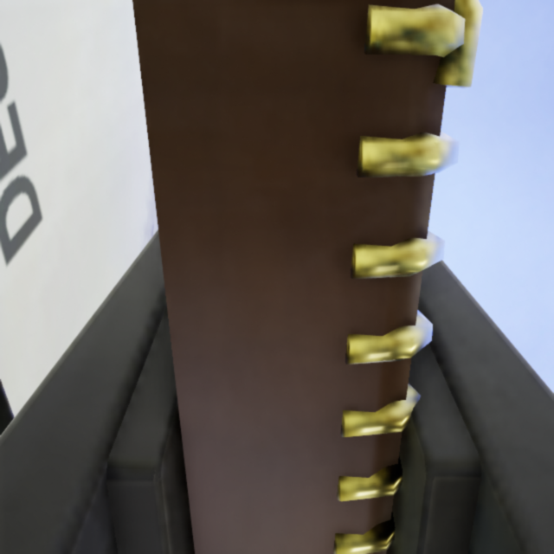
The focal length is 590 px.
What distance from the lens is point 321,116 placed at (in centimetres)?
2.7

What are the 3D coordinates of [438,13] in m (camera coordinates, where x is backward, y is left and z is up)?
(-0.025, -0.007, 0.011)

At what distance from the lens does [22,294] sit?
0.137 metres

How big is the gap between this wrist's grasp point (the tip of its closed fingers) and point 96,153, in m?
0.138

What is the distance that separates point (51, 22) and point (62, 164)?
0.119 ft

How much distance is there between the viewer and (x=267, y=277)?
3.1cm

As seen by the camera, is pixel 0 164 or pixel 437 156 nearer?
pixel 437 156

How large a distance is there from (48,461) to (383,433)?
1.9cm

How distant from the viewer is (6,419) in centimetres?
12.9

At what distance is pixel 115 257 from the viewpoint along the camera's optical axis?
0.214m

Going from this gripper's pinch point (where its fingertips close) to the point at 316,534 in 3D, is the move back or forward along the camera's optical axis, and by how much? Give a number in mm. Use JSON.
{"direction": "back", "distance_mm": 33}

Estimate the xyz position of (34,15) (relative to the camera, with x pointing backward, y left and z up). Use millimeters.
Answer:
(-143, 59, 63)

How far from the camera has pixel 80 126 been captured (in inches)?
6.91

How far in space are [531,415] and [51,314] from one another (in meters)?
0.141

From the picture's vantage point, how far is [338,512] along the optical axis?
0.040 m

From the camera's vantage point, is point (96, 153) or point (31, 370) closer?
point (31, 370)

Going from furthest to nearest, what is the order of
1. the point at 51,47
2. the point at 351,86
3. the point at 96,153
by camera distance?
the point at 96,153 → the point at 51,47 → the point at 351,86

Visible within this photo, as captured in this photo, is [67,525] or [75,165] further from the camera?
[75,165]

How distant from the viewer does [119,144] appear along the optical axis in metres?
0.219

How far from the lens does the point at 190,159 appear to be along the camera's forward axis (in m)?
0.028

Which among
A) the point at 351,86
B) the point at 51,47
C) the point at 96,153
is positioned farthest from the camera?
the point at 96,153

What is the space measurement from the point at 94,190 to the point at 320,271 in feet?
0.564

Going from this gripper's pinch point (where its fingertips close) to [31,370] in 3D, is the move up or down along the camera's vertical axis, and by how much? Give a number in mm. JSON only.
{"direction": "down", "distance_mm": 19}

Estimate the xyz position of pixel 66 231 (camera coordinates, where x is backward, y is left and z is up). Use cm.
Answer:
(-16.5, 5.9, 1.3)

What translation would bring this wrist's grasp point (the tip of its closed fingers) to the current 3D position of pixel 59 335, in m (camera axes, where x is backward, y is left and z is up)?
(-0.086, 0.060, -0.012)
